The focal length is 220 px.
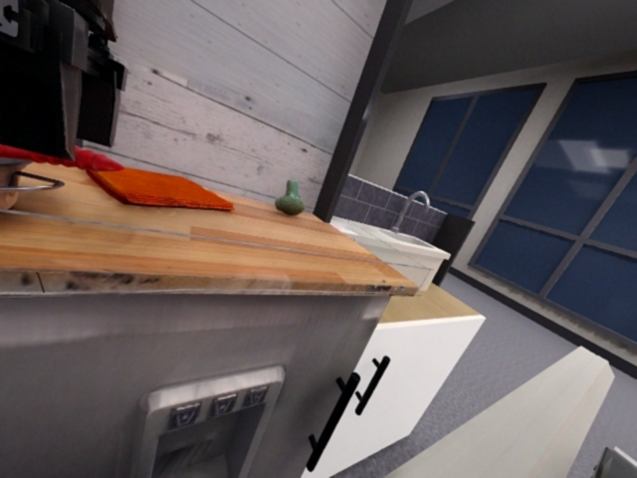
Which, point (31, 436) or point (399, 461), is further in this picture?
point (399, 461)

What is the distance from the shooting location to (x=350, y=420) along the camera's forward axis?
45.1 centimetres

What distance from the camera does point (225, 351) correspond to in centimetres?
18.4

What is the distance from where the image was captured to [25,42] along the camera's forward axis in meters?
0.068

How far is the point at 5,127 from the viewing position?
0.273ft

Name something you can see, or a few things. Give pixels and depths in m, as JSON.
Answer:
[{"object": "orange cloth", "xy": [133, 181], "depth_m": 0.213}, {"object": "green toy", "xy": [283, 204], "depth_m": 0.324}]

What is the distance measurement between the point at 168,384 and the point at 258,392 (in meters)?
0.075

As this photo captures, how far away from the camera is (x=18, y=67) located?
72 mm

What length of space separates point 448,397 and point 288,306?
3.679 ft

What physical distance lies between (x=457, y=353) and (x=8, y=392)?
0.741 metres

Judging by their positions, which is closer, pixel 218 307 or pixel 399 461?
pixel 218 307

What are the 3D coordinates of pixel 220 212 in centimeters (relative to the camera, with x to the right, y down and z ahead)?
(-11.0, -3.0, 24.9)

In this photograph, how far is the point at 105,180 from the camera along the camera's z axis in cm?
19.3

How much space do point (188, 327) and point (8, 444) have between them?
0.119 metres

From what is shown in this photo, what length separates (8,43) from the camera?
67 millimetres

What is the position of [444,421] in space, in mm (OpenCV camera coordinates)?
(466, 676, 819)

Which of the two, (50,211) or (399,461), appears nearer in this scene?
(50,211)

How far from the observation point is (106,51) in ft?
0.415
